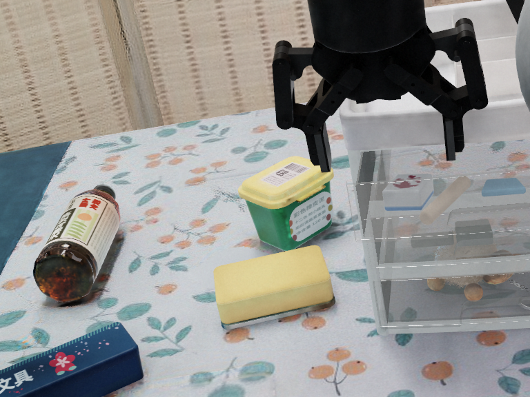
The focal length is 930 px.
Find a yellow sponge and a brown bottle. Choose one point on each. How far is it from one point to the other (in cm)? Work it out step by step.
Yellow sponge: at (284, 283), depth ≈ 88.2 cm
Brown bottle: at (76, 262), depth ≈ 95.8 cm
Offset across the image ≈ 21.4 cm
Depth offset = 95.8 − 88.2 = 7.6 cm
Straight-line distance = √(offset across the image² + depth offset²) = √(21.4² + 7.6²) = 22.7 cm
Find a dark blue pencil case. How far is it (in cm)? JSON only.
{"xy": [128, 369], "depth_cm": 83.1}
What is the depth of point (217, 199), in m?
1.142
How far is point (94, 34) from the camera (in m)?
1.579
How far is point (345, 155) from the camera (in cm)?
118.6
